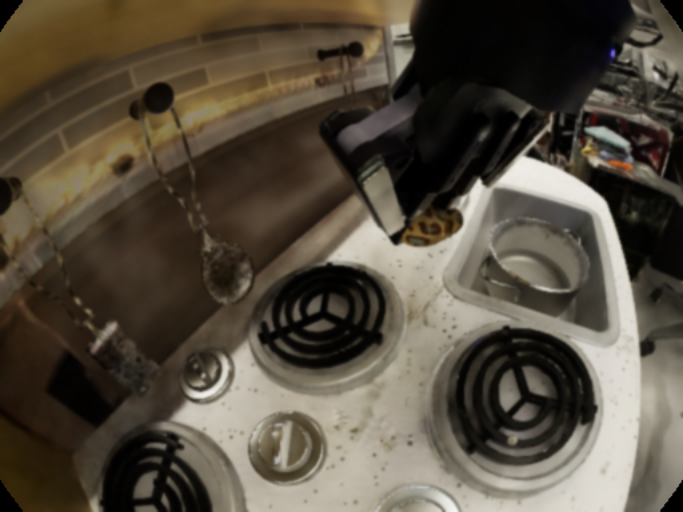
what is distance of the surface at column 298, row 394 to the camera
183 millimetres

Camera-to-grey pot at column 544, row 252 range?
310 millimetres

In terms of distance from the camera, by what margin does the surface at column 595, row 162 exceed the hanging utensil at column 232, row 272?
478 millimetres

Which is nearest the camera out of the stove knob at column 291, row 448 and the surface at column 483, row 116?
the surface at column 483, row 116

